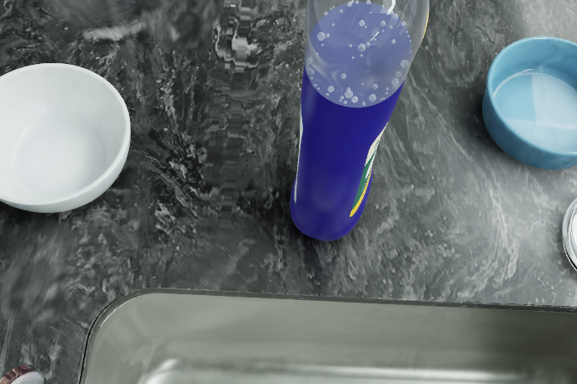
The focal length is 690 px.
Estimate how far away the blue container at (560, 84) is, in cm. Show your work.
Physical size ≈ 11.5 cm
Edge pixels: (560, 38), (560, 169)
Size in pixels = 169 − 38 = 131 px
Depth = focal length × physical size / size in pixels = 690 × 11.5 / 131 = 60.6 cm
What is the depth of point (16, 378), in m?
0.365
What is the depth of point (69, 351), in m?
0.480
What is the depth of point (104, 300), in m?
0.497
